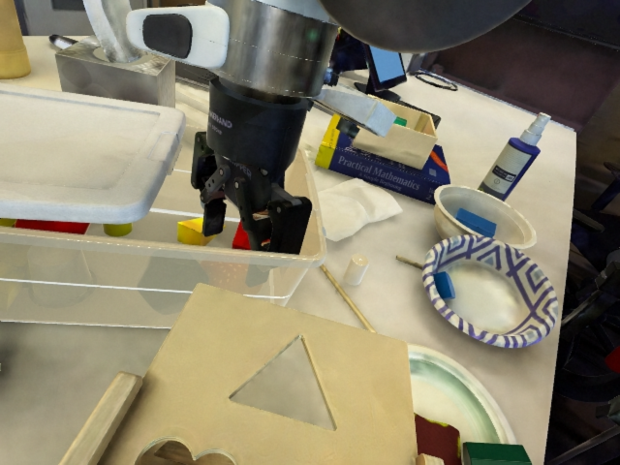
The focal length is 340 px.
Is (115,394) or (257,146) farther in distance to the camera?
(257,146)

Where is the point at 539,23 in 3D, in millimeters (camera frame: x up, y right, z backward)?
(804, 883, -1322)

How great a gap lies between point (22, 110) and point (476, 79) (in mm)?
1719

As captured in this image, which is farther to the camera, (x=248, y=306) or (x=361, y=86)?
(x=361, y=86)

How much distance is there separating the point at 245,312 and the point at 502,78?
5.722 feet

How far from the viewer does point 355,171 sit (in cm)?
61.3

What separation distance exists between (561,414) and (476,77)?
1407 millimetres

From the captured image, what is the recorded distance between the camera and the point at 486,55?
4.941 feet

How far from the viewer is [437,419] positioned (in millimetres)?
303

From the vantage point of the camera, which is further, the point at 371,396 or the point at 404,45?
the point at 371,396

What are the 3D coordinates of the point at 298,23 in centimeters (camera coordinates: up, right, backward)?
(12.2, -0.7, -20.0)

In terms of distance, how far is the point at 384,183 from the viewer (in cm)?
61.5

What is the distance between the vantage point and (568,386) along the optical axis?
0.843 m

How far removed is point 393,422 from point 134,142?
287 millimetres

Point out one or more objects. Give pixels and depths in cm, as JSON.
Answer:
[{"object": "blue patterned bowl", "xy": [514, 294], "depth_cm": 42.9}, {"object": "white napkin", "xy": [360, 206], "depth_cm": 52.1}, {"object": "white bin lid", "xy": [137, 144], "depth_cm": 29.5}]

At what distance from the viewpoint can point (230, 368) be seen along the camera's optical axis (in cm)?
15.9

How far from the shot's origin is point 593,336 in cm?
162.3

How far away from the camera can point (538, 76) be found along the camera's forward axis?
1.436 meters
